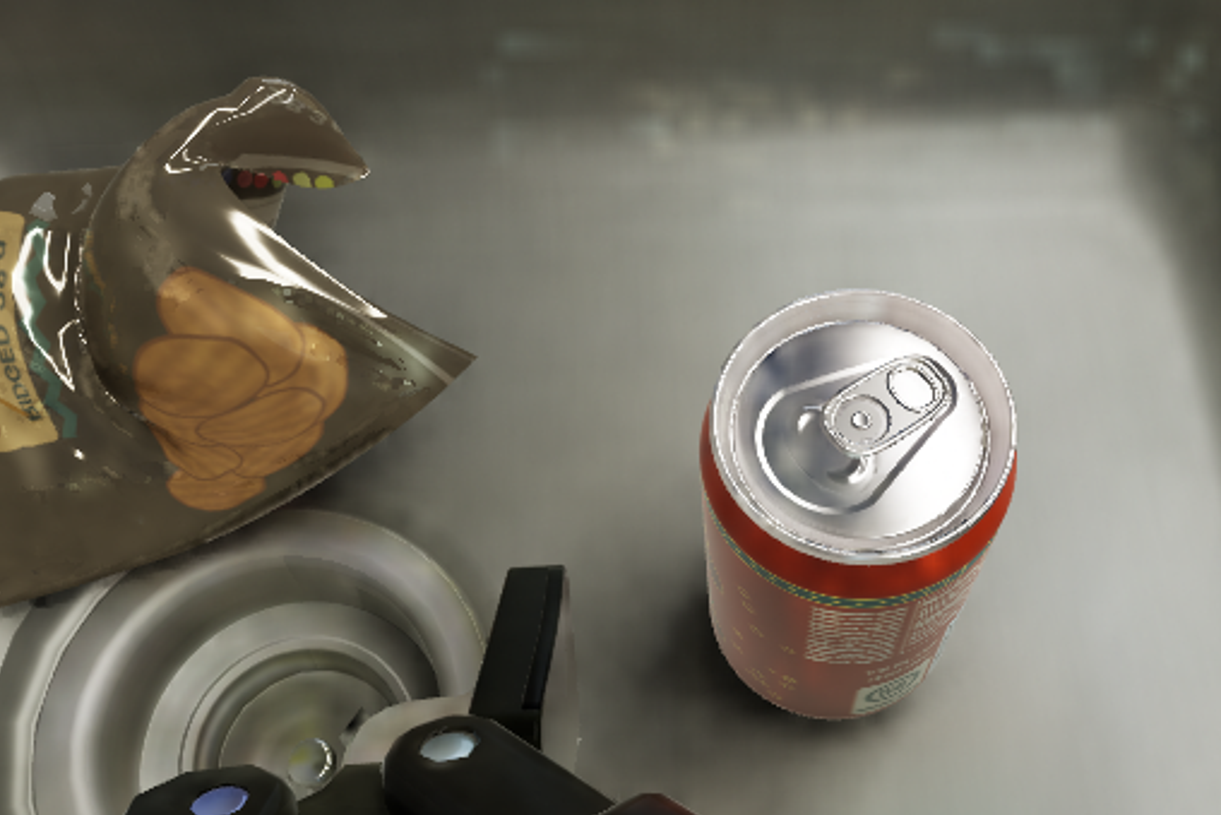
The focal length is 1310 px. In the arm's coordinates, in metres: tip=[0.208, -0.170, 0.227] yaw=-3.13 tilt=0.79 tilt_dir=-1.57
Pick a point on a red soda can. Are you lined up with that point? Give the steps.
Red soda can: at (816, 491)
Where the gripper would land, going straight down: (814, 802)
Offset right in the image: about -0.005 m
Offset up in the image: about 0.033 m
Image right, in the arm's axes = (cos(yaw), sin(yaw)) = (cos(-3.13), sin(-3.13)) = (-1.000, -0.012)
Image up, in the arm's axes = (-sin(yaw), cos(yaw)) = (0.012, -1.000)
Move = offset right * image right + offset up * image up = -0.005 * (-1.000, -0.012) + 0.033 * (0.012, -1.000) = (0.005, -0.033) m
Goal = tip + move = (0.208, -0.170) + (0.005, -0.033) = (0.213, -0.203) m
Distance to move = sqrt(0.005^2 + (-0.033)^2) = 0.033 m
Lined up (within 0.02 m)? 0.033 >= 0.02, so no
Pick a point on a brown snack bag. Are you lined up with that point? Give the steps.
Brown snack bag: at (39, 421)
Where the gripper would land, going straight down: (814, 802)
Offset right in the image: about -0.179 m
Offset up in the image: about 0.091 m
Image right, in the arm's axes = (cos(yaw), sin(yaw)) = (cos(-3.13), sin(-3.13)) = (-1.000, -0.012)
Image up, in the arm's axes = (-sin(yaw), cos(yaw)) = (0.012, -1.000)
Move = offset right * image right + offset up * image up = -0.179 * (-1.000, -0.012) + 0.091 * (0.012, -1.000) = (0.180, -0.089) m
Goal = tip + move = (0.208, -0.170) + (0.180, -0.089) = (0.388, -0.259) m
Distance to move = sqrt(0.180^2 + (-0.089)^2) = 0.201 m
Lined up (within 0.02 m)? 0.201 >= 0.02, so no
